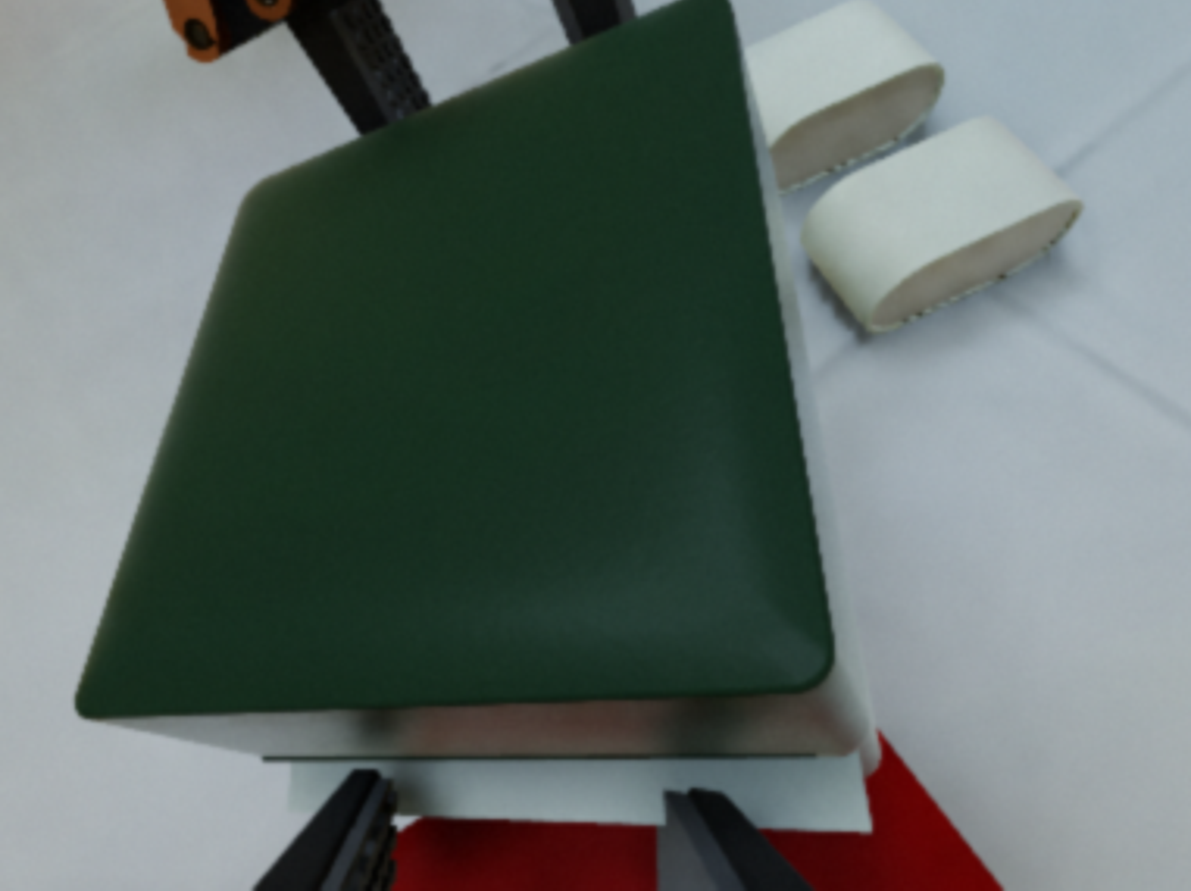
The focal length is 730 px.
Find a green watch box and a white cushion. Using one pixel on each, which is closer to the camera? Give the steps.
Green watch box: pixel (464, 498), depth ≈ 8.6 cm
White cushion: pixel (917, 242), depth ≈ 22.8 cm
Depths: 8.6 < 22.8
Answer: green watch box
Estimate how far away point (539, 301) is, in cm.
9.5
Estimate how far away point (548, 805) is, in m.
0.112
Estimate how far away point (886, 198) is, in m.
0.237
